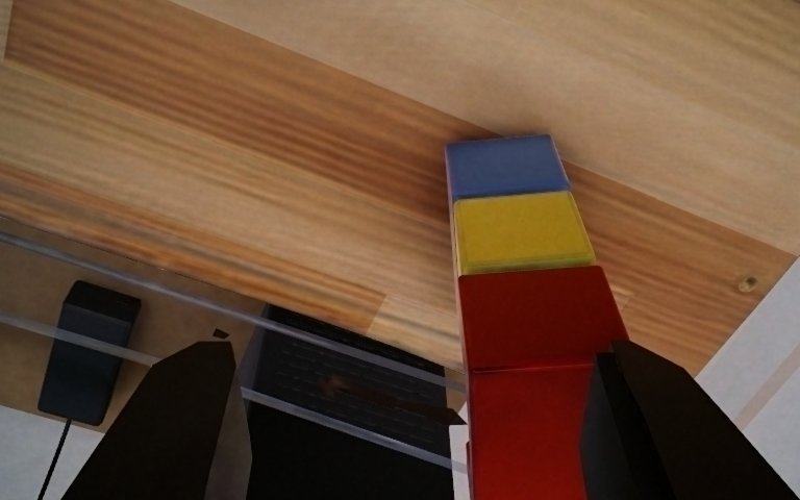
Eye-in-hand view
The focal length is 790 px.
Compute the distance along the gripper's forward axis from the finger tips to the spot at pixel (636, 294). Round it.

0.10 m

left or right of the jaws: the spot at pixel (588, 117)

right

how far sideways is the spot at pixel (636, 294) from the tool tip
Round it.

right 0.07 m

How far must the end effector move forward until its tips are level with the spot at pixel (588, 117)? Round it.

0.10 m

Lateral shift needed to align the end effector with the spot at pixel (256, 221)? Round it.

left 0.04 m

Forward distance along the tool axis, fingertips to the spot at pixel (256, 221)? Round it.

0.10 m

